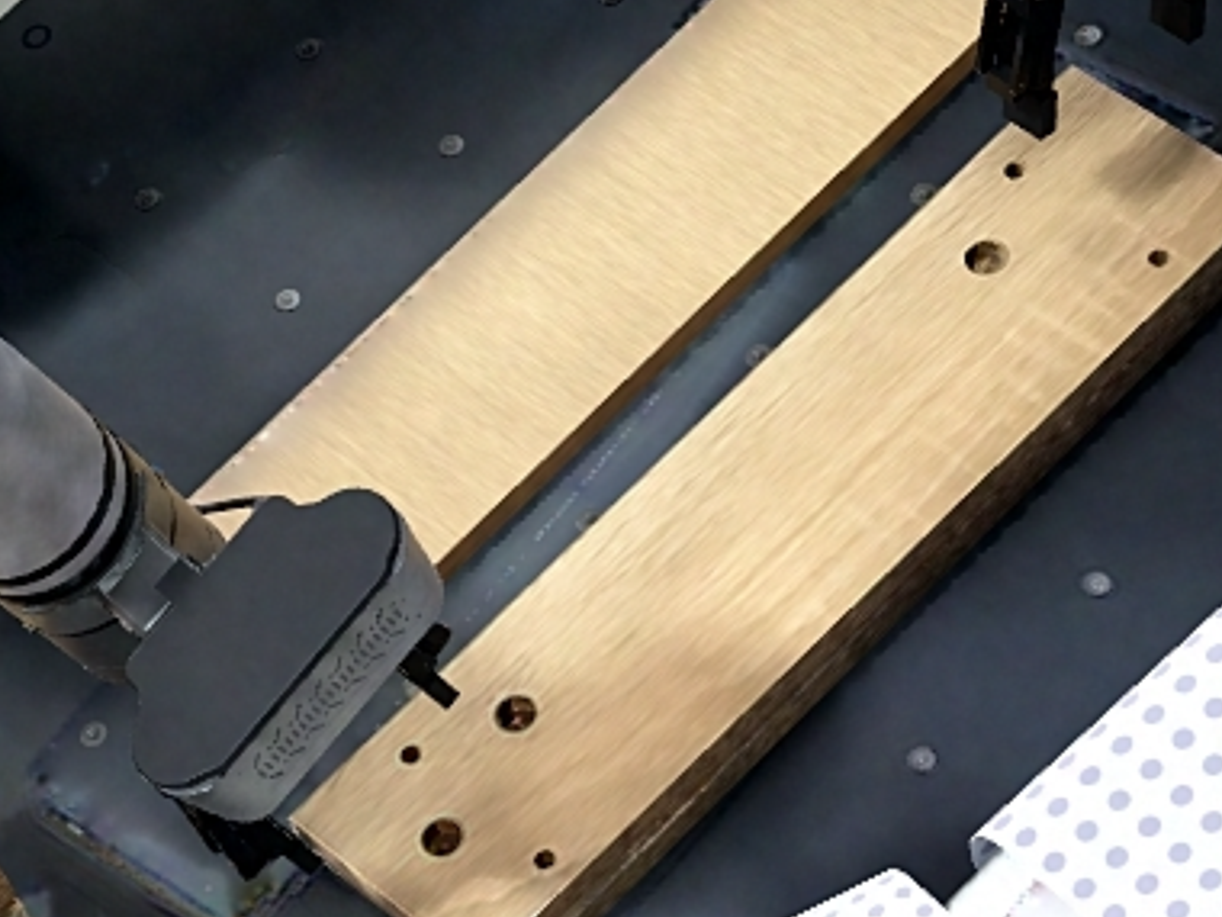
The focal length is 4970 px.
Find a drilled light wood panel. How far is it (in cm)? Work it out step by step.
Location: (869, 378)
Edges: (383, 907), (1179, 128)
Apparent span = sqrt((1179 - 383)^2 + (907 - 128)^2) = 1114 px
Real span ≈ 37.7 cm
Distance from the camera = focal length * real span / apparent span = 4970 * 37.7 / 1114 = 168.2 cm
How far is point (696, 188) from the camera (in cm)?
171.8
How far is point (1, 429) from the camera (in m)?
1.324
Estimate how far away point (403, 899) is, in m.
1.590
